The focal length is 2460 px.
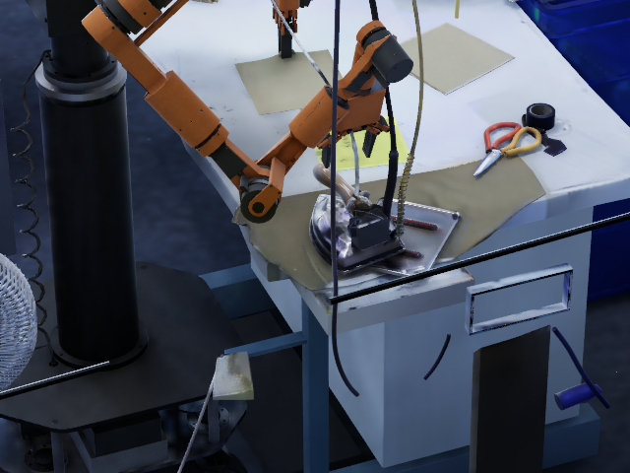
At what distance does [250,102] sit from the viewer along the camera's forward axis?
4.77 metres

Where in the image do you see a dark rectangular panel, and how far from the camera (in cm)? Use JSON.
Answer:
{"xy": [499, 434], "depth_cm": 438.6}

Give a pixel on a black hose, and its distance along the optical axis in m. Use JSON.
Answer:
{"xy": [390, 180], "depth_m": 4.217}

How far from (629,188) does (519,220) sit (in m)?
0.23

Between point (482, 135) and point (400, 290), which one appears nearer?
point (400, 290)

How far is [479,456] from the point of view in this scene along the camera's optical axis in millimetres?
4402

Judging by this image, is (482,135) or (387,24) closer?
(482,135)

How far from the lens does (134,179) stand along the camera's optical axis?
234.66 inches

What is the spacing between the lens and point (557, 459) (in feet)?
16.60

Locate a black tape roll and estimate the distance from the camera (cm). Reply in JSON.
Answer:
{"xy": [544, 112], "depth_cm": 470.4}

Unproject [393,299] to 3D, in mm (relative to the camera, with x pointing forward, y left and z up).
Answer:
(4248, -135, -108)

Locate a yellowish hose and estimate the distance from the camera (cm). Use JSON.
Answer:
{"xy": [409, 168], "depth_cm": 421.3}

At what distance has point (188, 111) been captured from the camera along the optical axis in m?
3.99

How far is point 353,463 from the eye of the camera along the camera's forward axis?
501.5 centimetres

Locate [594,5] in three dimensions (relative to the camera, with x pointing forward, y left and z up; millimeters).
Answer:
(5073, -576, 476)

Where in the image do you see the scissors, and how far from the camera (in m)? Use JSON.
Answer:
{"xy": [508, 150], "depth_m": 4.605}

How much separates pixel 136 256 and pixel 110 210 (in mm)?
1175

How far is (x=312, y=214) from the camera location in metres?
4.40

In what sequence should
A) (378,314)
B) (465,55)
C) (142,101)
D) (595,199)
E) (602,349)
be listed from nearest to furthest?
(378,314)
(595,199)
(465,55)
(602,349)
(142,101)

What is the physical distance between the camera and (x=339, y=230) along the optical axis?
14.184 feet

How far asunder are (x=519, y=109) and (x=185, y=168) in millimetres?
1449

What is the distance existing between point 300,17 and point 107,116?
0.75 meters

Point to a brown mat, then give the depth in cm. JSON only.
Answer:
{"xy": [513, 189], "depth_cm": 451.2}
